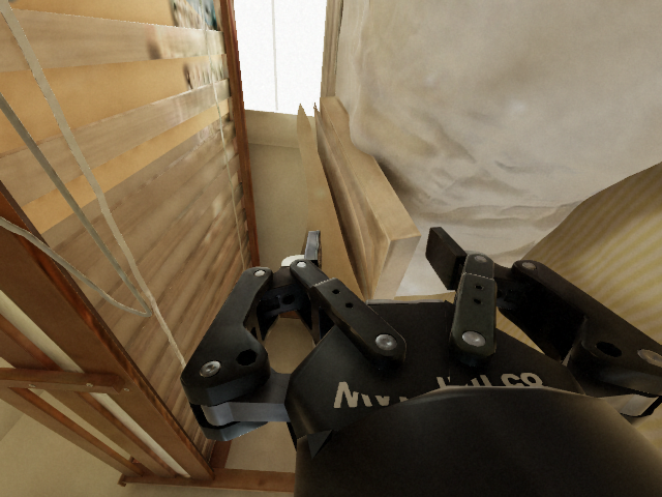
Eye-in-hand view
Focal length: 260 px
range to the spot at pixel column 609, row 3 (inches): 3.4
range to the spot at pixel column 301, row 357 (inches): 73.8
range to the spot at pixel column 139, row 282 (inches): 25.7
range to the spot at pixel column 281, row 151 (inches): 52.2
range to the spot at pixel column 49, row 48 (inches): 15.9
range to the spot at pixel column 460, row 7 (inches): 4.4
